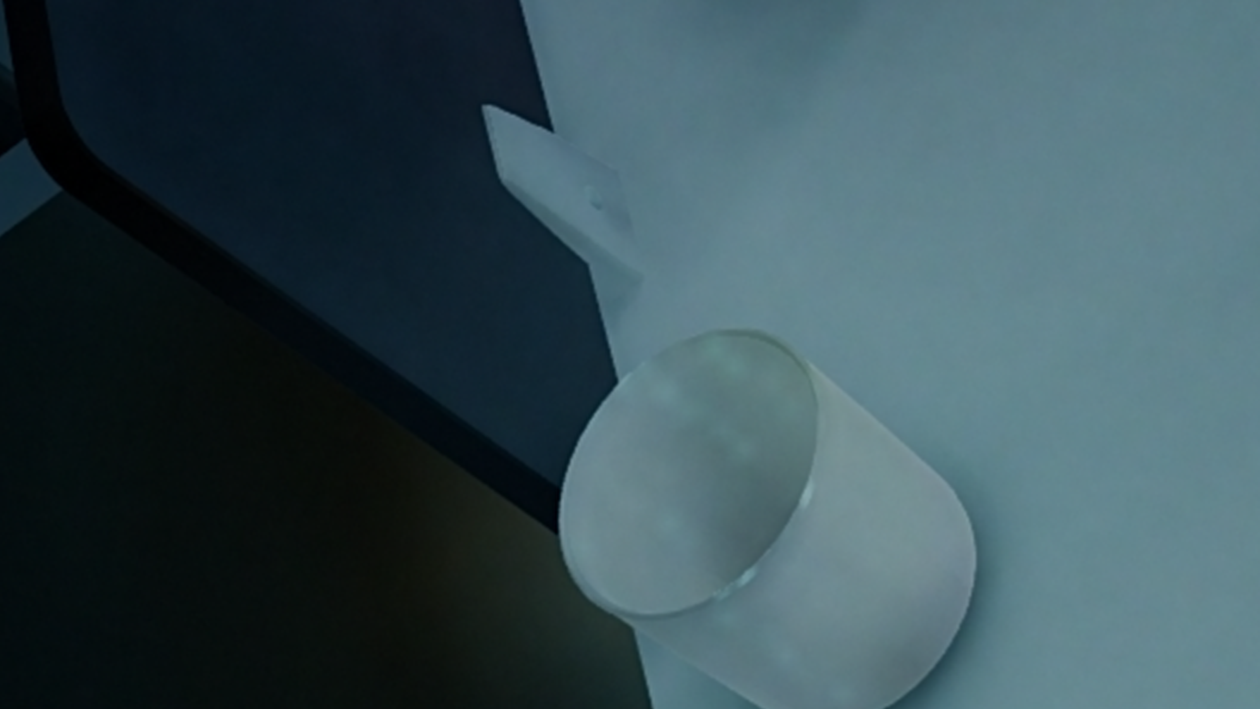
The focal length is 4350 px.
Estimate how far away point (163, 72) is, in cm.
104.6
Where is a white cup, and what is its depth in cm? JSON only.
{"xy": [779, 485], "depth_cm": 115.3}
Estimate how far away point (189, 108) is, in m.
1.049
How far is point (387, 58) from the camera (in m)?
1.174
